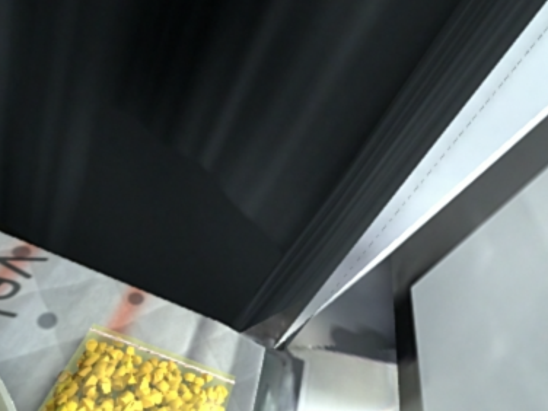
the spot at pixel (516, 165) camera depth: 12.0 inches
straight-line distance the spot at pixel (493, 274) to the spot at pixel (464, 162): 5.0 inches
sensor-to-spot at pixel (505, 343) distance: 9.7 inches
